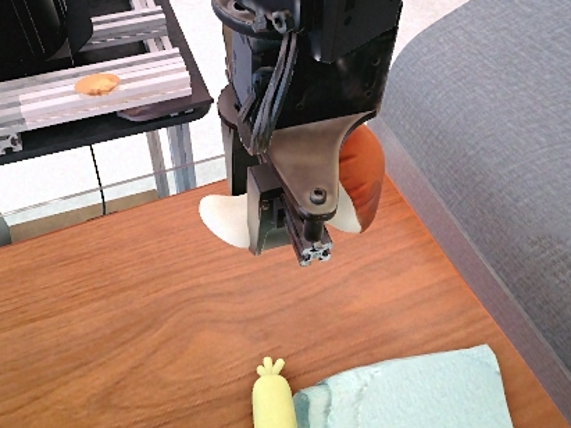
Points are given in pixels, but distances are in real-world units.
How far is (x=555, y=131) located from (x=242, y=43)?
0.30m

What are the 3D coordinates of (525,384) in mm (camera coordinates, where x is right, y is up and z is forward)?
(131, -93, 332)

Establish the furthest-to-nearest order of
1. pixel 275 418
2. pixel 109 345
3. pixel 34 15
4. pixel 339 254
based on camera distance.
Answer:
pixel 34 15, pixel 339 254, pixel 109 345, pixel 275 418

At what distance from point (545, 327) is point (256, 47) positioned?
331mm

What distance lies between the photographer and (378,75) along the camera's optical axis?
0.19 m

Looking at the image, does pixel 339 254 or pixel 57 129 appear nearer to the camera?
pixel 339 254

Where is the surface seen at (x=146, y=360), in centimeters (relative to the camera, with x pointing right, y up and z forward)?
(-7.7, -8.0, 33.2)

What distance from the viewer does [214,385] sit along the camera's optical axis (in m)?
0.33

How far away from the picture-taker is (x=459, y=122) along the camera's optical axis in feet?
1.49

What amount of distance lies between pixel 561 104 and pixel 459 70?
0.08 metres

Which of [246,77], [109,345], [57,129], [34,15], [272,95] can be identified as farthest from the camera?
[57,129]

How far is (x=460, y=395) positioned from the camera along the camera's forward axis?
1.050ft

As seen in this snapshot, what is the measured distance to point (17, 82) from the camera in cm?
46.0

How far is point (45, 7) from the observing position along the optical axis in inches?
17.60

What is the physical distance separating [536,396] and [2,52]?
430 mm

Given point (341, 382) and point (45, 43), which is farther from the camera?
point (45, 43)

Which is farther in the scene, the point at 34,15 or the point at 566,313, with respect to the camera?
the point at 34,15

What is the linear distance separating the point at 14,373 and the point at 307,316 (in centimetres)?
16.3

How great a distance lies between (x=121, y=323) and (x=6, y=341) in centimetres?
6.3

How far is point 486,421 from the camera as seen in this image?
0.31 m

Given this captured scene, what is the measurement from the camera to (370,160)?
0.769ft

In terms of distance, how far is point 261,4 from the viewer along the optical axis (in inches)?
5.58

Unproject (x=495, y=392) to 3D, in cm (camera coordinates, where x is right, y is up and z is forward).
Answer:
(11.1, -9.4, 32.2)
